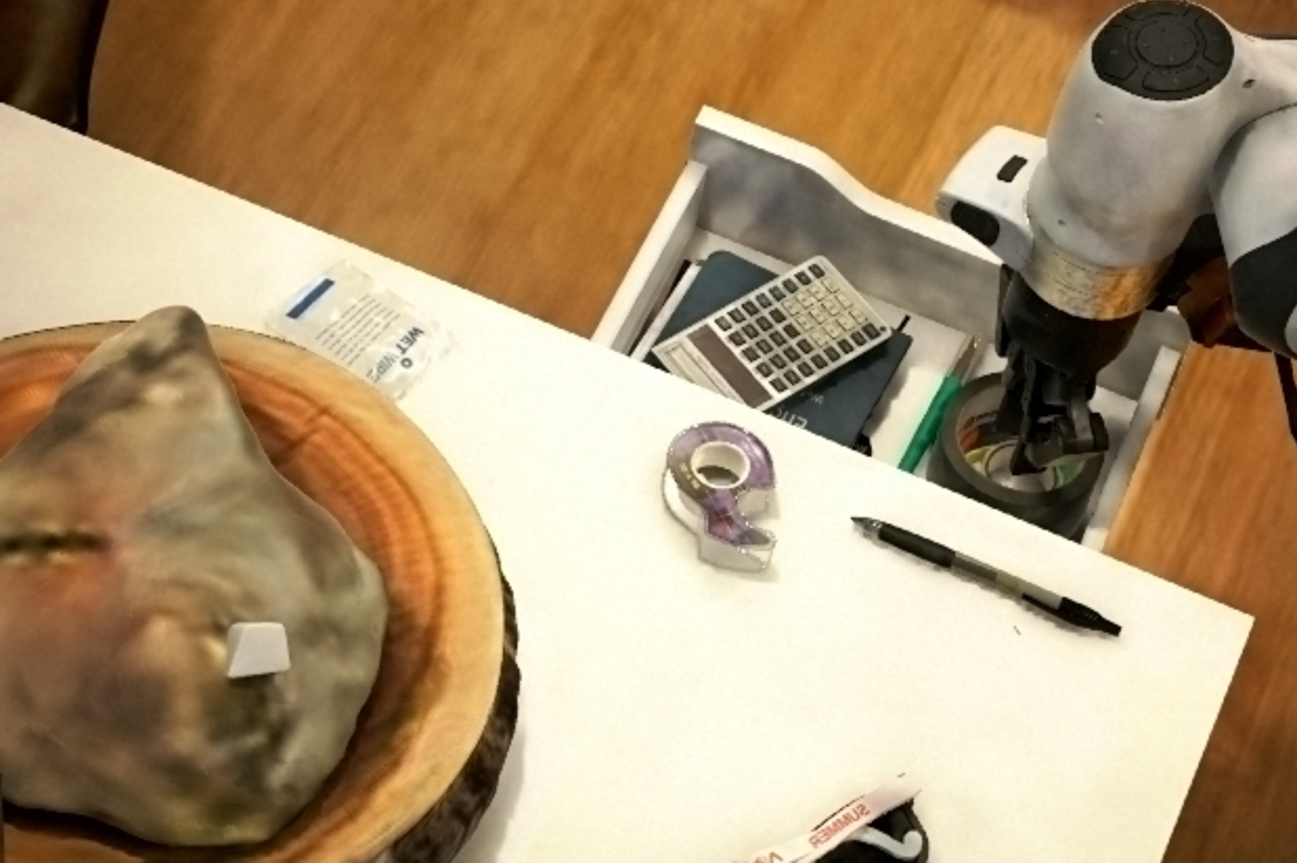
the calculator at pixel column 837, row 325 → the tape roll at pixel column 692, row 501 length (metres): 0.40
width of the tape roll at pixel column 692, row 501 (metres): 0.05
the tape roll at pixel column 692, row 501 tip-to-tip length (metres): 0.08
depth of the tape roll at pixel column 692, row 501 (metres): 1.74
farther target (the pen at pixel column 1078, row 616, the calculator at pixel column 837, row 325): calculator
